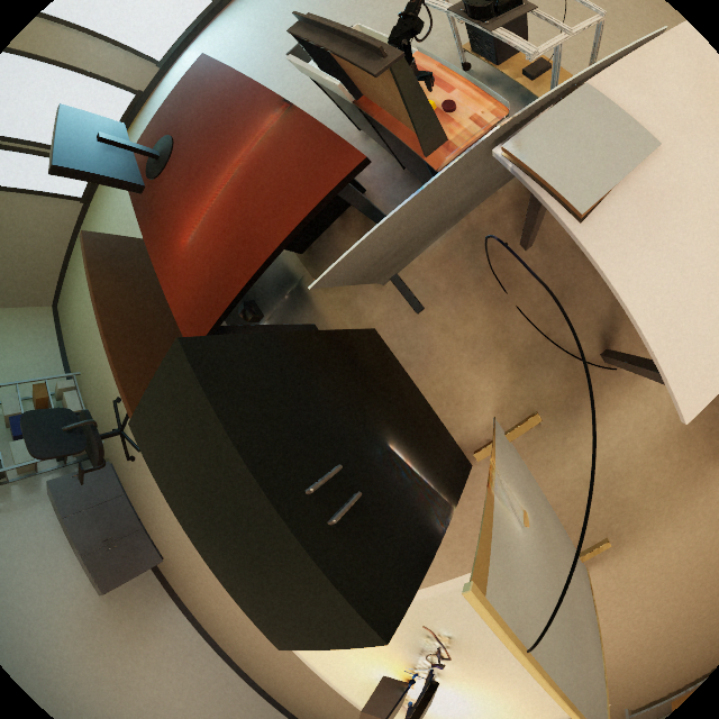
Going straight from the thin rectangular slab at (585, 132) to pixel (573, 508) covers 141 centimetres.
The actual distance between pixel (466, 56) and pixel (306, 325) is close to 163 centimetres.
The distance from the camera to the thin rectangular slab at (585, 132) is 43 centimetres.
